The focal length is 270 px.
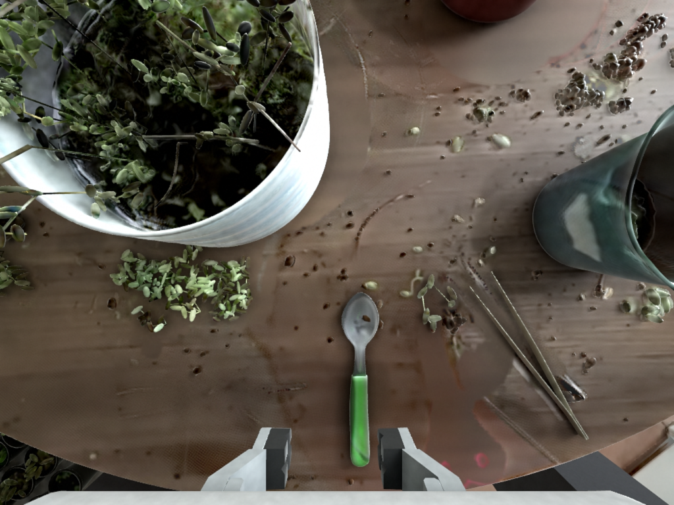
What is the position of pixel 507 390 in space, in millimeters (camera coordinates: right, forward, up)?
(139, 222, -113)

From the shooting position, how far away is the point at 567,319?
223 millimetres

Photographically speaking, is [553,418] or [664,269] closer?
[664,269]

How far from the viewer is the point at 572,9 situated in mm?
225

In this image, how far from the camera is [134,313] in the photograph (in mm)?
218

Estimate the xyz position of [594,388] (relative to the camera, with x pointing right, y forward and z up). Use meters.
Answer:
(0.210, 0.222, -0.111)

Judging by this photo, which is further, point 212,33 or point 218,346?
point 218,346

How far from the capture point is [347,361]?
22.3cm

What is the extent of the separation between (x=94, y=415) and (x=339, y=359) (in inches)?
8.12

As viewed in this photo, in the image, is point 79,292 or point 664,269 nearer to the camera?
point 664,269

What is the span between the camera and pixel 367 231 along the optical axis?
0.735ft

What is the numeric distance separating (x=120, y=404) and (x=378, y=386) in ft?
0.69

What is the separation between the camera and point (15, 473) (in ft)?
1.53

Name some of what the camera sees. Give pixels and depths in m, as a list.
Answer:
- green handled spoon (355, 329): 0.221 m
- tweezers (529, 338): 0.216 m

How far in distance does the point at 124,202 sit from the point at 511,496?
0.740 feet

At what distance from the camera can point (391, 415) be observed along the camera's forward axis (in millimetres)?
223

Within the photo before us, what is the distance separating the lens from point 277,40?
16.3cm

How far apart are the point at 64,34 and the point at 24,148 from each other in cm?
10.6
